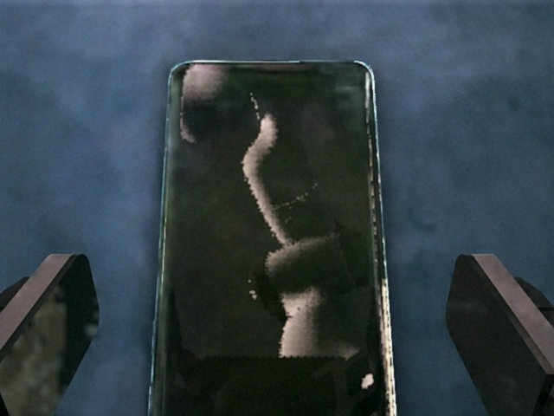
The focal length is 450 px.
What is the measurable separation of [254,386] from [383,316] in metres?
0.045

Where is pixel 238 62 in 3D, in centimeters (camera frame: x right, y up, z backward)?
(-1.4, 5.3, -16.4)

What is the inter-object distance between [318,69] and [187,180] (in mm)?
62

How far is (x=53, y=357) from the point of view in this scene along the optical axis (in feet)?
0.289

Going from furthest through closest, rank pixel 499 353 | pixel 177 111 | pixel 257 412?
pixel 177 111 → pixel 257 412 → pixel 499 353

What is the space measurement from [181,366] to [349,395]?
5.2 cm

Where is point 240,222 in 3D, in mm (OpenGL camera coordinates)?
(-12, -5, -150)

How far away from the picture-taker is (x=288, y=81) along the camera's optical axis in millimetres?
162

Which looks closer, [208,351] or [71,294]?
[71,294]

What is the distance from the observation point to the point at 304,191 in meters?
0.152

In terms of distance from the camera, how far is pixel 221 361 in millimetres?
139

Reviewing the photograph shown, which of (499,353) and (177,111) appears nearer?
(499,353)

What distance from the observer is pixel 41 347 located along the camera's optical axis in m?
0.084

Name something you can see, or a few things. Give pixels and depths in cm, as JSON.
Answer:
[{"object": "black smartphone", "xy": [270, 314], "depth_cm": 14.2}]

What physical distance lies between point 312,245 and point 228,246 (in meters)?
0.028

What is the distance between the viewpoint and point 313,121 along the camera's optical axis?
15.9 cm

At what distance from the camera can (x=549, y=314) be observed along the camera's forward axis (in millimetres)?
88

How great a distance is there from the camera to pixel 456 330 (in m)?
0.104
